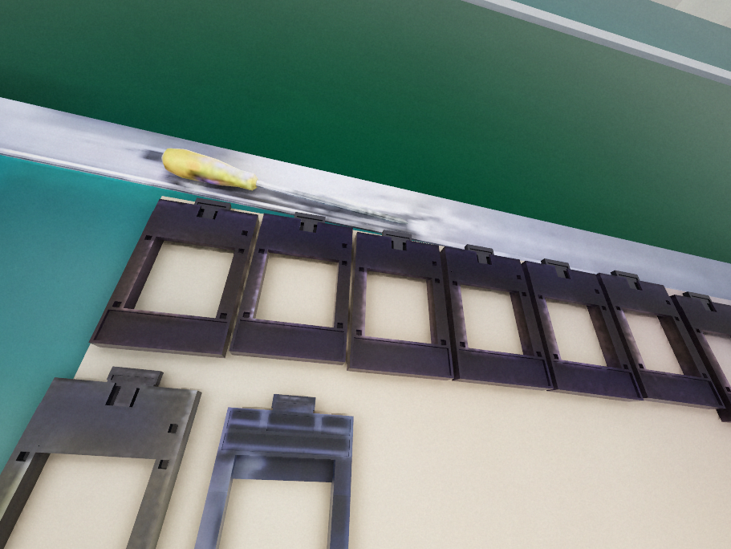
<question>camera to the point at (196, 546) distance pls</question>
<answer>It's about 8.5 centimeters away.</answer>
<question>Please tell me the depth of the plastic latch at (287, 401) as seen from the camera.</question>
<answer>It's roughly 11.6 centimeters from the lens.</answer>
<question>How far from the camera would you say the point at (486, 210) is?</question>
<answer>Roughly 22.5 centimeters from the viewpoint.</answer>
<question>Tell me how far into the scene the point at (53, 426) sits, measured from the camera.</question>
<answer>About 9.0 centimeters.</answer>
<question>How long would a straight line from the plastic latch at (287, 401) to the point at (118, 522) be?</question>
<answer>~6.8 centimeters</answer>
